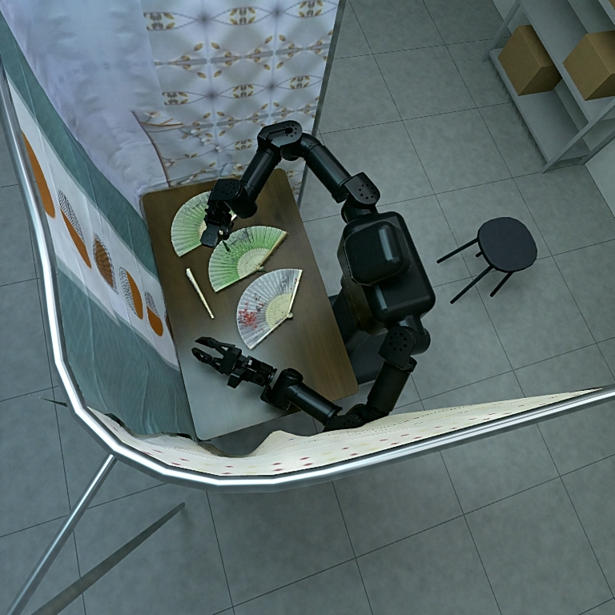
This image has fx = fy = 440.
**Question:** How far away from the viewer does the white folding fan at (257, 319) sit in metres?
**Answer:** 1.63m

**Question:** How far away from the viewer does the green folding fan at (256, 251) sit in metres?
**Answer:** 1.71m

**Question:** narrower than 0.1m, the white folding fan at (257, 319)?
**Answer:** nope

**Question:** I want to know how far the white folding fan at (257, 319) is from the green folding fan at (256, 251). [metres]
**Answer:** 0.28m

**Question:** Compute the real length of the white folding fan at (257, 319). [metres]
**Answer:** 0.31m

